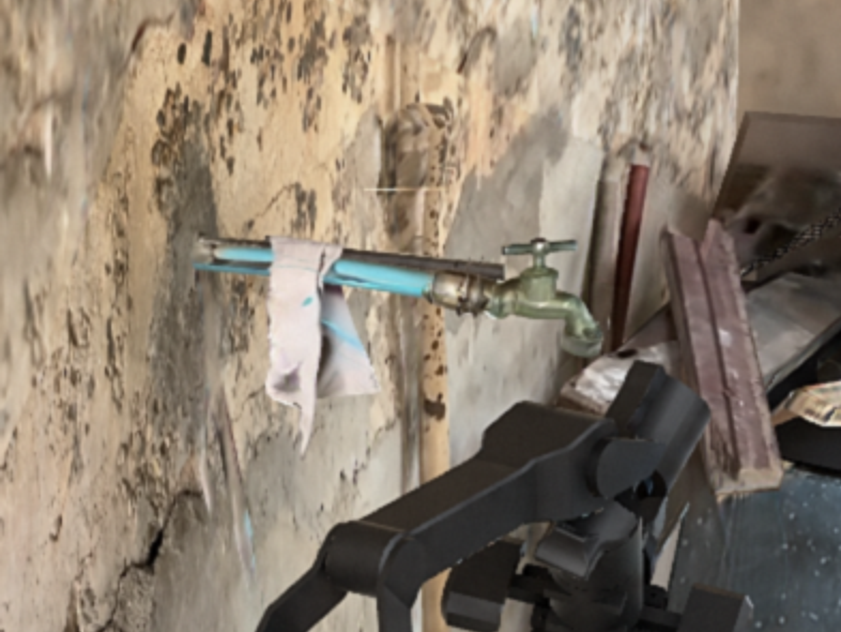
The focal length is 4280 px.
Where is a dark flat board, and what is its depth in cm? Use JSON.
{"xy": [769, 198], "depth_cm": 370.6}
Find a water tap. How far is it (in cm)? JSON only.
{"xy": [583, 339], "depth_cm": 271.4}
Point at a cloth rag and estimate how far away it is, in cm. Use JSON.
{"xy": [319, 360], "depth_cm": 276.6}
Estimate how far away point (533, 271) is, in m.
2.71
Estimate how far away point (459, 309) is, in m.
2.71
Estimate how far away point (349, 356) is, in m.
2.77
